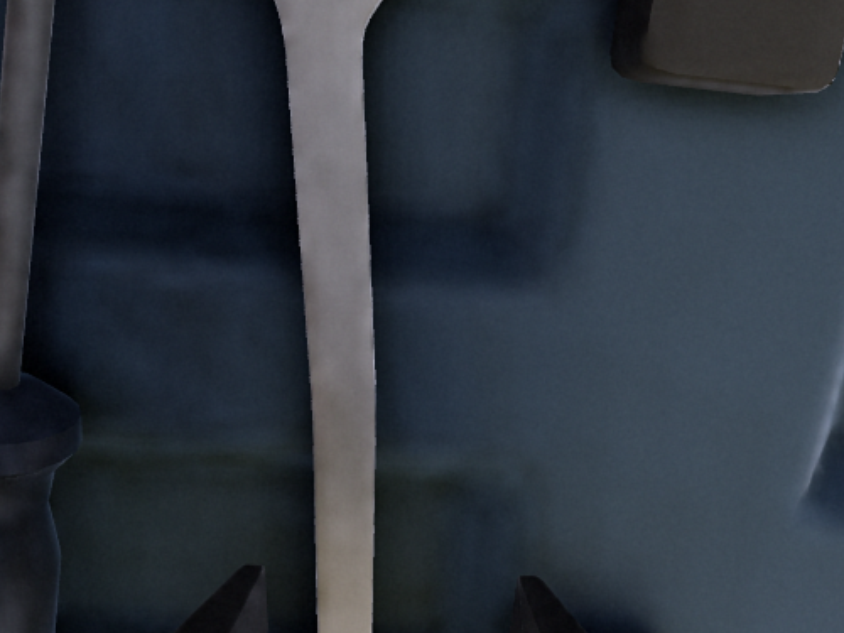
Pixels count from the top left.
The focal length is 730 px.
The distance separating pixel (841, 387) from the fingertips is 8.5 cm.
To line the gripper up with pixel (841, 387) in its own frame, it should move 7.6 cm to the right and 1.8 cm up.
